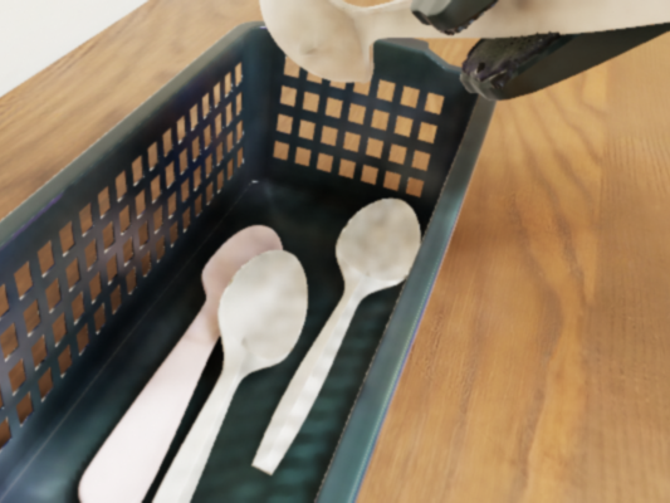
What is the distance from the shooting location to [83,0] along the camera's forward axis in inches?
21.43

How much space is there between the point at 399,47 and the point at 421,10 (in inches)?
10.04

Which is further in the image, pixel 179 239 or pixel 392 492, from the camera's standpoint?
pixel 179 239

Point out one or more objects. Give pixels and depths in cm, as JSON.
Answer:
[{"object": "white spoon", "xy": [376, 242], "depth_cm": 39.6}, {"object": "dark plastic basket", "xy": [263, 186], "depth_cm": 43.3}]

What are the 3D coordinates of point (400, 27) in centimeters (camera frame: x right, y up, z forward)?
(1.4, 4.7, 17.2)

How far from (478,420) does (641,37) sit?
8.86 inches

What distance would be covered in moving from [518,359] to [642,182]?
19.7cm

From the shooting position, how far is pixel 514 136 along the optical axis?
0.53 m

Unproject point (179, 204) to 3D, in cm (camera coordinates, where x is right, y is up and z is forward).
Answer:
(-6.8, 2.0, 35.3)

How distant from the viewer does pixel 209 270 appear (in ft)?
1.19

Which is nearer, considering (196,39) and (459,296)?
(459,296)

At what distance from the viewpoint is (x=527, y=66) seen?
129 mm

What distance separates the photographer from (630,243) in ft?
1.45

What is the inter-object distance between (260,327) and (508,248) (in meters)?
0.15

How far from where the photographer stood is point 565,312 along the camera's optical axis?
38.8 centimetres

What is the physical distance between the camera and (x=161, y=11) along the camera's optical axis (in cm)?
61.9

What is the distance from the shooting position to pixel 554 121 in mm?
551

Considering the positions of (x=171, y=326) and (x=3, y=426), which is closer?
(x=3, y=426)
